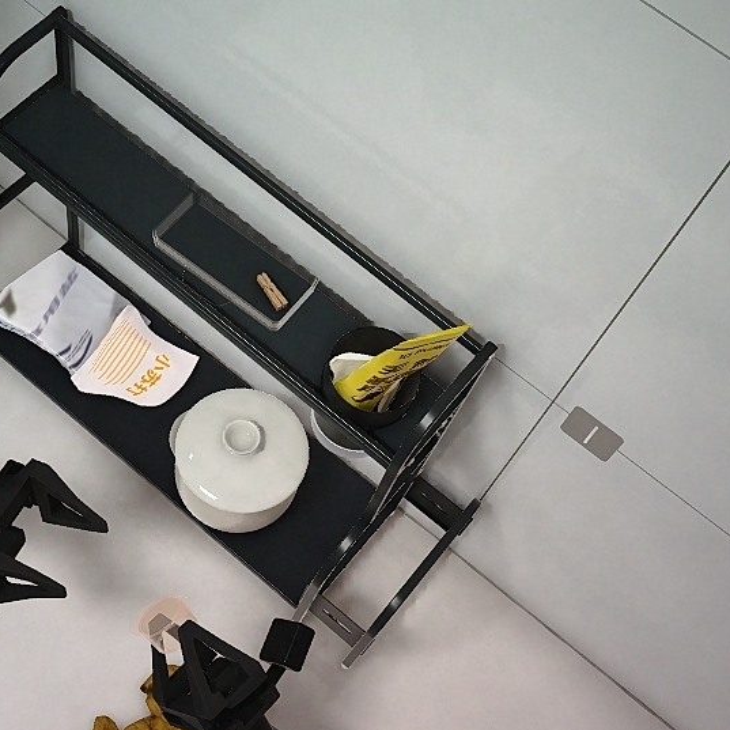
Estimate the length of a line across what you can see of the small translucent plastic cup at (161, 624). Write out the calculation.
Real size ≈ 4.8 cm
Opposite edges: (149, 642), (183, 595)
Size in pixels = √((183 - 149)² + (642 - 595)²) = 58 px
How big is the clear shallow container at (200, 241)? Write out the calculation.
Real size ≈ 14.5 cm
Opposite edges: (164, 217), (295, 311)
Size in pixels = √((295 - 164)² + (311 - 217)²) = 161 px
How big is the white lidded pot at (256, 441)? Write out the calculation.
Real size ≈ 13.7 cm
Opposite edges: (175, 451), (308, 451)
Size in pixels = 308 - 175 = 133 px
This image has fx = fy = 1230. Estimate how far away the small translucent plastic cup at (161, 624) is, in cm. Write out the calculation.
Depth = focal length · real size / size in pixels = 1230 · 4.8 / 58 = 101.8 cm
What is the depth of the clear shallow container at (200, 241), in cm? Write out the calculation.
Depth = focal length · real size / size in pixels = 1230 · 14.5 / 161 = 110.8 cm
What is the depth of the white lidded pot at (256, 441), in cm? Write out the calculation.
Depth = focal length · real size / size in pixels = 1230 · 13.7 / 133 = 126.7 cm
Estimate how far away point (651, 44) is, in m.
0.698
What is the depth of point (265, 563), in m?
1.306
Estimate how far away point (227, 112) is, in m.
1.049
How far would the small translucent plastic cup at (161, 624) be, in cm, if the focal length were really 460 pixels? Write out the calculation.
Depth = focal length · real size / size in pixels = 460 · 4.8 / 58 = 38.1 cm
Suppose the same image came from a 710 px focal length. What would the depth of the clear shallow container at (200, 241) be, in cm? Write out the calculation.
Depth = focal length · real size / size in pixels = 710 · 14.5 / 161 = 63.9 cm
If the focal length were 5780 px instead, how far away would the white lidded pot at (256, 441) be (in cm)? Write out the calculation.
Depth = focal length · real size / size in pixels = 5780 · 13.7 / 133 = 595.4 cm
